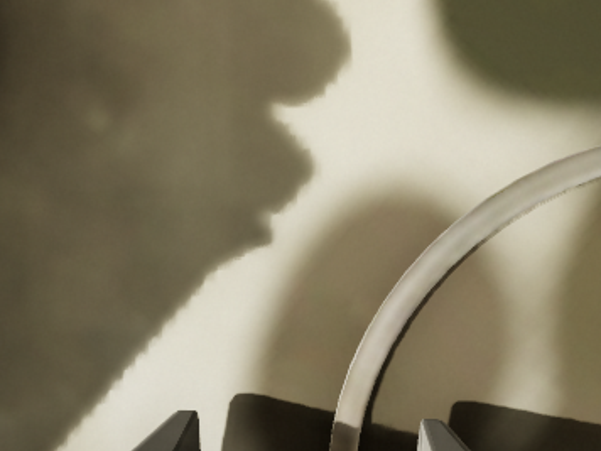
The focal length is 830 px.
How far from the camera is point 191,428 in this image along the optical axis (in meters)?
0.11

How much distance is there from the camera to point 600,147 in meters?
0.11

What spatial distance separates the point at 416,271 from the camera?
4.55 inches

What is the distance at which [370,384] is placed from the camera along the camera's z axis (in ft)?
0.39

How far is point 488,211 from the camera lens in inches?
4.44

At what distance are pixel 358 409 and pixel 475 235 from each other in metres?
0.03

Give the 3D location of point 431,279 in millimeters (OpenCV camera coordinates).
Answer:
(18, 8, 115)

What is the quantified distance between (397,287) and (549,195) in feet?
0.08

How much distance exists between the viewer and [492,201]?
0.371 ft

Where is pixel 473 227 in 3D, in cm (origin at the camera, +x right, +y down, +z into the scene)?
(2.4, 0.0, 11.3)

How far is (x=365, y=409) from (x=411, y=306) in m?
0.02

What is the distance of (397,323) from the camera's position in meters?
0.12

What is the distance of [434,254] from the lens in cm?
11.5

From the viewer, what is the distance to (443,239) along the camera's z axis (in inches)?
4.52

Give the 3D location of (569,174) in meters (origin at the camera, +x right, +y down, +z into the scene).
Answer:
(0.037, -0.007, 0.111)
